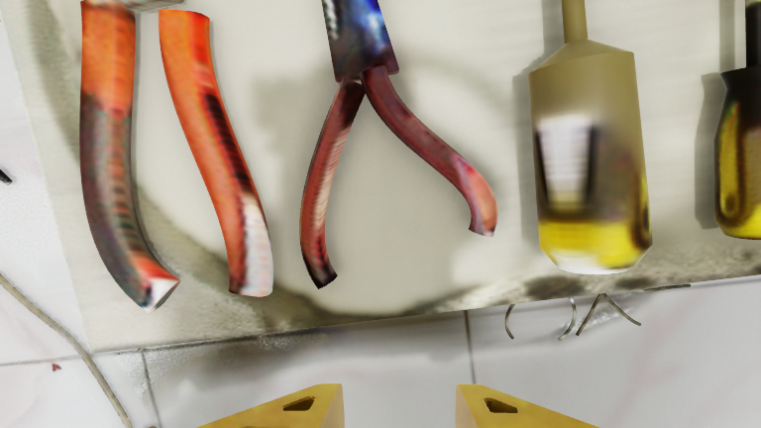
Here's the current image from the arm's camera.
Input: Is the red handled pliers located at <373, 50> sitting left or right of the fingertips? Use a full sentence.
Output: Compared with the jaws, the red handled pliers located at <373, 50> is off to the left.
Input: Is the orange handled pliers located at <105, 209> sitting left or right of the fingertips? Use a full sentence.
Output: Compared with the jaws, the orange handled pliers located at <105, 209> is off to the left.
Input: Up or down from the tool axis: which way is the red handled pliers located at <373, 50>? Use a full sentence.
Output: To aim directly at the red handled pliers located at <373, 50>, the end effector must shift, in its own frame, up.
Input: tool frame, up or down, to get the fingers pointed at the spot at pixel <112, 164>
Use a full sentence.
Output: For pointing at the spot at pixel <112, 164>, the required vertical shift in the gripper frame is up.
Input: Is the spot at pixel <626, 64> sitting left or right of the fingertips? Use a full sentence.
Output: Compared with the jaws, the spot at pixel <626, 64> is off to the right.
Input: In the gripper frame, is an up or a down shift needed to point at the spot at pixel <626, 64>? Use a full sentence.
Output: In the end effector's frame, the vertical direction toward the spot at pixel <626, 64> is up.
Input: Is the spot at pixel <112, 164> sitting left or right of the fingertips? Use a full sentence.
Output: Compared with the jaws, the spot at pixel <112, 164> is off to the left.
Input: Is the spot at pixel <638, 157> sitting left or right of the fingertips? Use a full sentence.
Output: Compared with the jaws, the spot at pixel <638, 157> is off to the right.
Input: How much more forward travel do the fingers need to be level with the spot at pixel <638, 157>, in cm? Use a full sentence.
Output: The forward distance from the fingertips along the tool axis to the spot at pixel <638, 157> is 7.3 cm.
